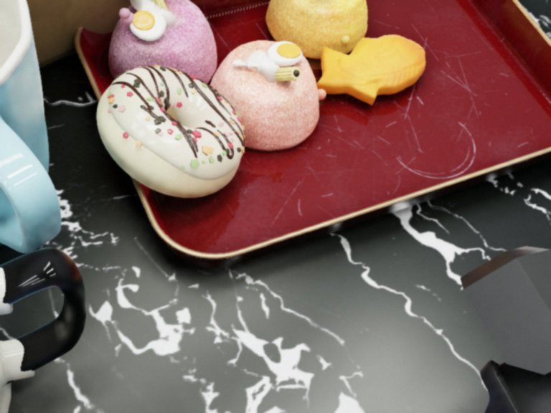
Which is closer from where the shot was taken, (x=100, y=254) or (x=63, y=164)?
(x=100, y=254)

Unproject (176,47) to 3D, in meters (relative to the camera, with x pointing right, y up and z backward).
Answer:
(-0.048, 0.077, -0.411)

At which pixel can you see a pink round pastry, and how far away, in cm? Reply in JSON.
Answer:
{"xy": [253, 87], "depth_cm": 40.0}

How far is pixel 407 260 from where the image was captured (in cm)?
39.4

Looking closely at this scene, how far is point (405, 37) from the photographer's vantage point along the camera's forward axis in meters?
0.47

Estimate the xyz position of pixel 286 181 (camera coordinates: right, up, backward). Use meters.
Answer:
(0.005, 0.012, -0.408)

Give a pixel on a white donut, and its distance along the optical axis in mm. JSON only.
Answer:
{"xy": [158, 110], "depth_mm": 364}

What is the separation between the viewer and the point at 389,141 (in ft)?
1.41

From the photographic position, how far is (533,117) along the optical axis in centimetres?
44.7

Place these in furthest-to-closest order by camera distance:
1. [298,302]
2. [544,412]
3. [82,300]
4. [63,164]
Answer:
[63,164]
[298,302]
[82,300]
[544,412]

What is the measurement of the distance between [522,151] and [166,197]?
183mm

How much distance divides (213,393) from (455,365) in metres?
0.10

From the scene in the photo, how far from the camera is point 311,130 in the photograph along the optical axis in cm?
42.2

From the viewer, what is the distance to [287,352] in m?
0.36

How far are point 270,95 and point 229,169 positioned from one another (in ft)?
0.15

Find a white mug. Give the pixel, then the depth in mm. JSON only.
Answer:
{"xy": [28, 269], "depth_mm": 273}

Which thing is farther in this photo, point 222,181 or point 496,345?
point 222,181

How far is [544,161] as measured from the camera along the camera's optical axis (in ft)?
1.43

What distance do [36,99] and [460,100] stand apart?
23.0cm

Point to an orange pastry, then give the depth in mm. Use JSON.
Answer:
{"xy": [354, 76], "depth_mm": 433}

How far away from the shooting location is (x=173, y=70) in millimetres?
391
